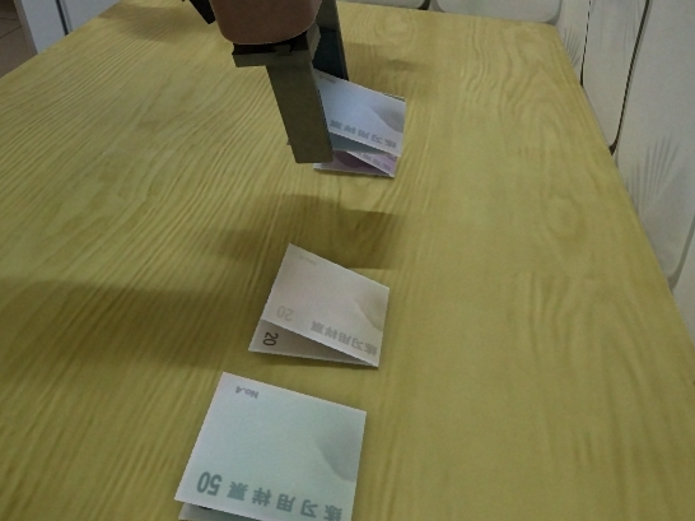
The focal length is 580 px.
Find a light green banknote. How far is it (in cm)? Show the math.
Position in the image: (259, 482)
Endpoints: (194, 444), (358, 468)
Apparent size = √((358 − 194)² + (468 − 444)²) = 166 px
Actual size ≈ 7.4 cm
Depth = focal length × actual size / apparent size = 580 × 7.4 / 166 = 25.9 cm
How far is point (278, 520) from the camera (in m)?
0.239
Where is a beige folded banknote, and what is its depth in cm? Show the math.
Position in the image: (331, 301)
Endpoints: (268, 296), (381, 339)
Apparent size = √((381 − 268)² + (339 − 296)²) = 121 px
Actual size ≈ 6.8 cm
Depth = focal length × actual size / apparent size = 580 × 6.8 / 121 = 32.6 cm
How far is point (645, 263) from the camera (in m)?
0.412
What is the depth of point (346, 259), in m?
0.389
